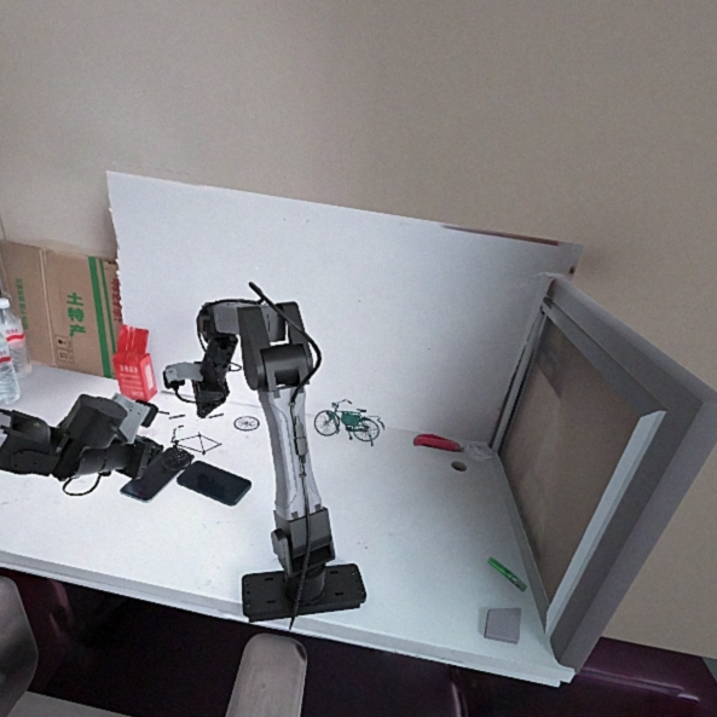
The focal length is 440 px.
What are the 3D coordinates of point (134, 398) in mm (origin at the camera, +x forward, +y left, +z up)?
(1162, 615, -109)

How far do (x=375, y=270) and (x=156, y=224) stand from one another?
1.738ft

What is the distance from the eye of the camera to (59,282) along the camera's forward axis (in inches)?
45.46

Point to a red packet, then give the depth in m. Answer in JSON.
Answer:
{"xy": [128, 368], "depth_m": 1.124}

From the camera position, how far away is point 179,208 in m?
0.998

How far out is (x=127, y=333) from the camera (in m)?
1.128

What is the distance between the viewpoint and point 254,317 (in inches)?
24.89

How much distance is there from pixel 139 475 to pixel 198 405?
0.222 metres

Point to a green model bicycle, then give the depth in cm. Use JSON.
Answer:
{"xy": [351, 420], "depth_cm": 110.9}

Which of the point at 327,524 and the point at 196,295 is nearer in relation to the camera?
the point at 327,524

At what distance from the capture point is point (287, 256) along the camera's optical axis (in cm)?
102.8

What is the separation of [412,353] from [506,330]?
21.8cm

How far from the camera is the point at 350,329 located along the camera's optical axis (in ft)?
3.578

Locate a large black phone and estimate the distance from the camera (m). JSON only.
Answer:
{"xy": [196, 474], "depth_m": 0.924}

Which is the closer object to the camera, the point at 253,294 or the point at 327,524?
the point at 327,524

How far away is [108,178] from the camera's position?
98.1cm

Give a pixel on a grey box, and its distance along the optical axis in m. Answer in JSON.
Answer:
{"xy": [503, 620], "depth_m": 0.727}

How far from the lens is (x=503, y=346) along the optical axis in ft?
3.544

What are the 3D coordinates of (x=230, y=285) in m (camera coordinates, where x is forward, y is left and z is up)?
(1.066, 0.315, 0.179)

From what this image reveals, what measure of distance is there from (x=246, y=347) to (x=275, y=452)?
16.6cm
